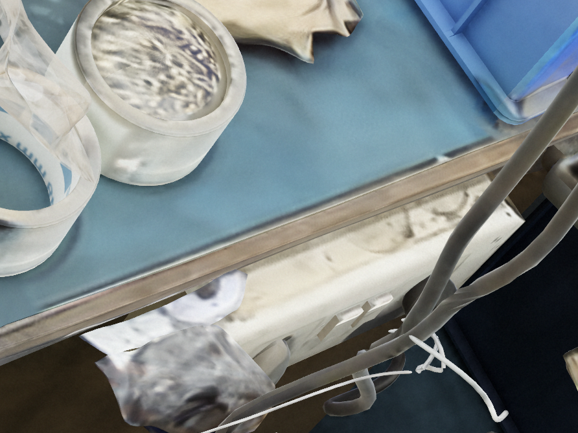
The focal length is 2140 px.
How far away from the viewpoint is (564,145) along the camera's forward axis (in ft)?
4.281

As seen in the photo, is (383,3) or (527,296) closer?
(383,3)

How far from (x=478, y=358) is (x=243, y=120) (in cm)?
94.5

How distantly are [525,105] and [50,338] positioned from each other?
319 mm

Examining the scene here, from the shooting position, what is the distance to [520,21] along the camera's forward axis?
115.3 centimetres

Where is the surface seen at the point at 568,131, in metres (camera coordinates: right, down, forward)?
(0.158, -0.048, 1.209)

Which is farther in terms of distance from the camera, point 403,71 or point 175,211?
point 403,71

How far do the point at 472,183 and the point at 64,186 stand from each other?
0.922 feet

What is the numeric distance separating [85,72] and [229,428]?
0.184 m

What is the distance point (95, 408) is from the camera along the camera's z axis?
4.475 feet

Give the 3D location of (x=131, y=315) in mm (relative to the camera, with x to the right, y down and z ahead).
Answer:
(-83, 52, 1122)

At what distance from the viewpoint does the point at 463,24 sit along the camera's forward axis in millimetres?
1181

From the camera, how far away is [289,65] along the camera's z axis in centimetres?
114.2

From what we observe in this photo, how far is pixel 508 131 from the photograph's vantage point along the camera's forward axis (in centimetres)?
118.5

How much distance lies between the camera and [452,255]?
842 millimetres

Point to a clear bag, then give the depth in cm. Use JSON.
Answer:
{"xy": [26, 91], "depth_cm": 93.0}

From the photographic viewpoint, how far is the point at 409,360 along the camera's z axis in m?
1.996

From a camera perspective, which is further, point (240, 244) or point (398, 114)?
point (398, 114)
